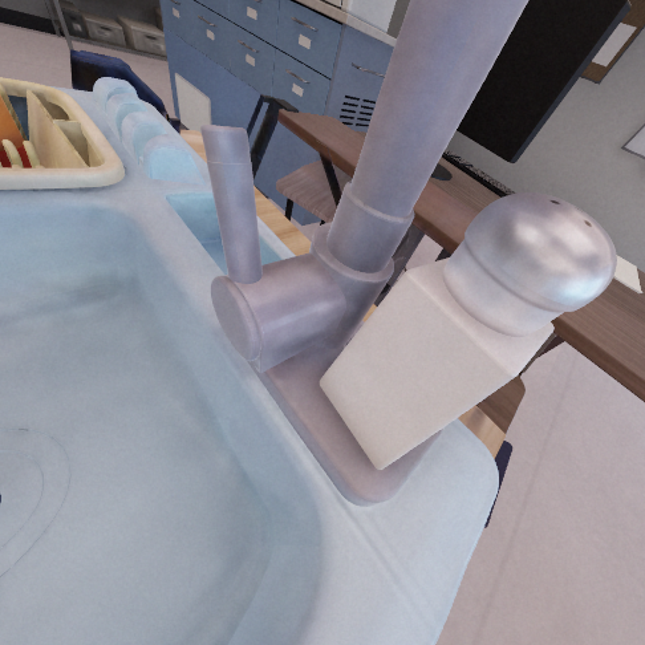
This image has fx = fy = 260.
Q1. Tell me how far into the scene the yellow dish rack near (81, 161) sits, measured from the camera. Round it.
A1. Approx. 0.15 m

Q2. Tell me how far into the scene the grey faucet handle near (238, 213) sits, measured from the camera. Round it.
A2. Approx. 0.06 m

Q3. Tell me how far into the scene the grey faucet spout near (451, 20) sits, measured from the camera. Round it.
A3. Approx. 0.04 m

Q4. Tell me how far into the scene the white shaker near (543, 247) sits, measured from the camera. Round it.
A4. Approx. 0.04 m

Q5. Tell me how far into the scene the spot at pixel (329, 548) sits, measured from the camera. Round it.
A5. Approx. 0.08 m

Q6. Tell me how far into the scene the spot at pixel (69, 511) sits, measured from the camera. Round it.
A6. Approx. 0.11 m

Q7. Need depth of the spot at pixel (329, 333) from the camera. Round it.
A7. Approx. 0.10 m

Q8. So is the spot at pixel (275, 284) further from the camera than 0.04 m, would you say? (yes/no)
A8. Yes

